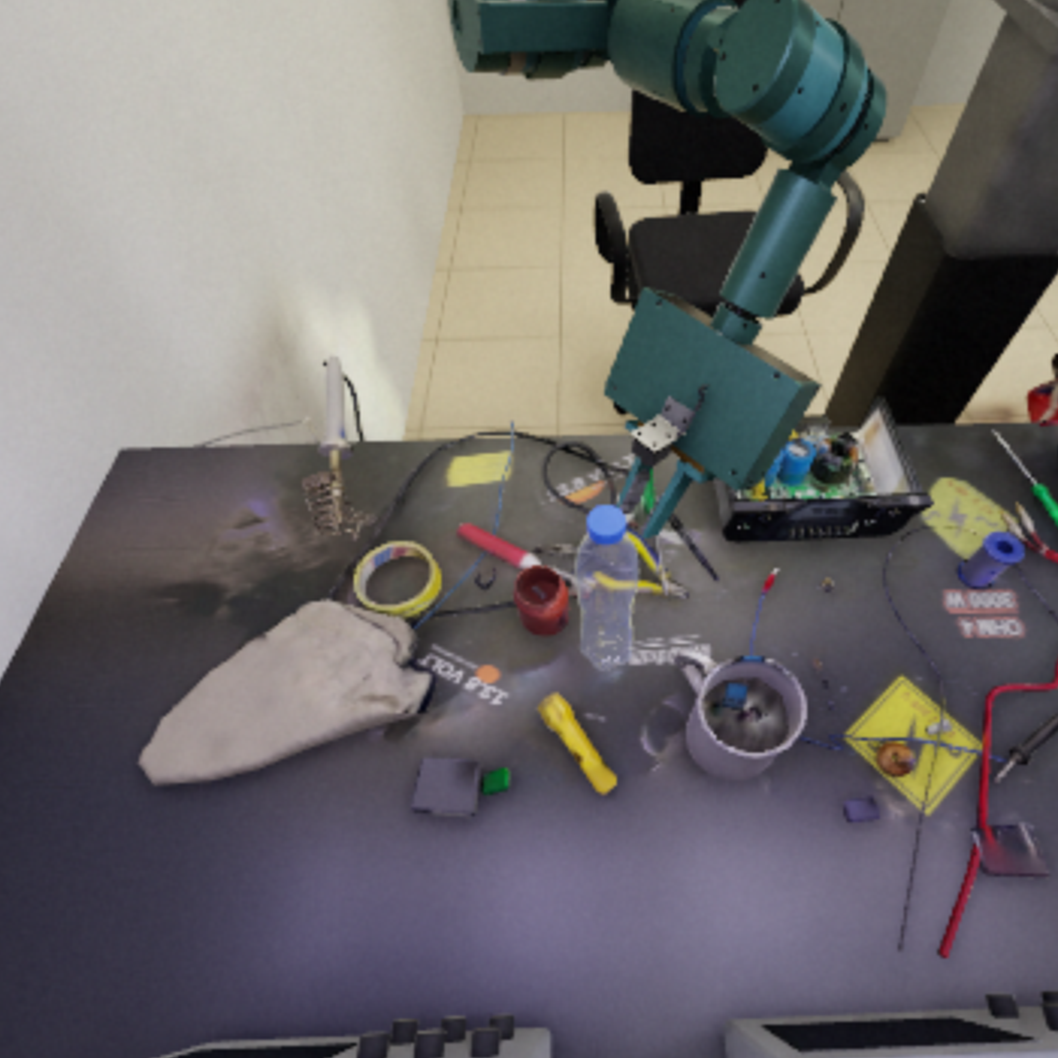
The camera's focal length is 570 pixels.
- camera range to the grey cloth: 54.6 centimeters
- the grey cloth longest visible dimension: 25.2 centimeters
